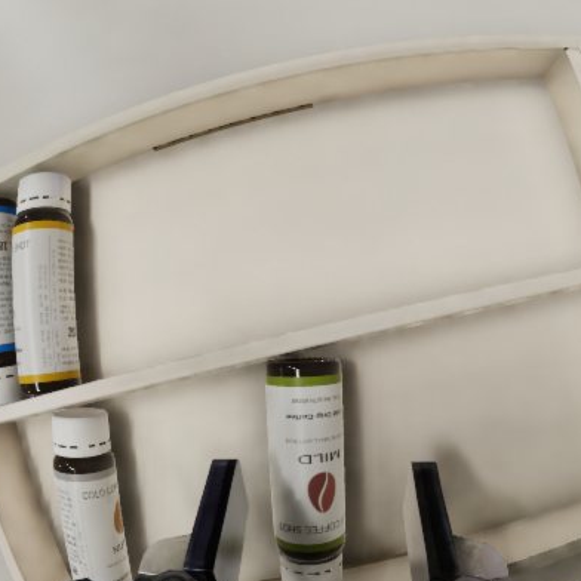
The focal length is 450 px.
Query: Give me the depth of the surface at x=70, y=417. (Unit: centimetres) Use a full sentence.
Result: The image puts the surface at x=70, y=417 at a depth of 14 centimeters.
Query: Along the viewing direction, how far away is the bottle @ x=45, y=319 in centimetres? Tell me briefly.
Result: The bottle @ x=45, y=319 lies at roughly 14 centimeters from the camera.
Query: The surface at x=338, y=171 is how far from the camera in centimetres? Use a full sentence.
Result: The distance from the camera to the surface at x=338, y=171 is 16 centimeters.
Query: Which is nearer in depth, the surface at x=200, y=512 or the surface at x=559, y=21? Use a full sentence.
Result: Between the surface at x=559, y=21 and the surface at x=200, y=512, the nearer to the camera turns out to be the surface at x=200, y=512.
Query: Check: the surface at x=346, y=563 nearer than 10 centimeters to camera? Yes or no?
Result: No.
Query: distance camera the surface at x=467, y=279
(Unit: centimetres) Use a full sentence.
Result: From the lens, the surface at x=467, y=279 is about 15 centimeters away.
Query: Tell me if the surface at x=392, y=140 is nearer to the camera than 8 centimeters. Yes or no?
Result: No.
Query: What distance is there between the bottle @ x=45, y=319 and the surface at x=467, y=279 in centimetres? Tell me briefly.
Result: The bottle @ x=45, y=319 and the surface at x=467, y=279 are 15 centimeters apart.
